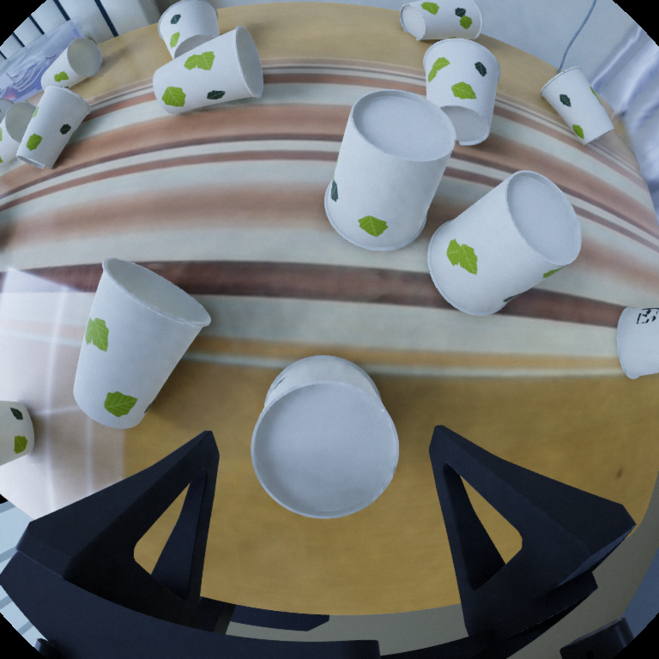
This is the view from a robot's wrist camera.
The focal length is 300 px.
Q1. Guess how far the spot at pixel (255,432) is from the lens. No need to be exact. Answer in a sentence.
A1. Along the camera's viewing axis, the spot at pixel (255,432) is 10 cm out.

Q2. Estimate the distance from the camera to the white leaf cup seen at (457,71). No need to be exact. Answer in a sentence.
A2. The distance from the camera to the white leaf cup seen at (457,71) is 16 cm.

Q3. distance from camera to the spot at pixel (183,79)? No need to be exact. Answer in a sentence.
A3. Relative to the camera, the spot at pixel (183,79) sits at a depth of 16 cm.

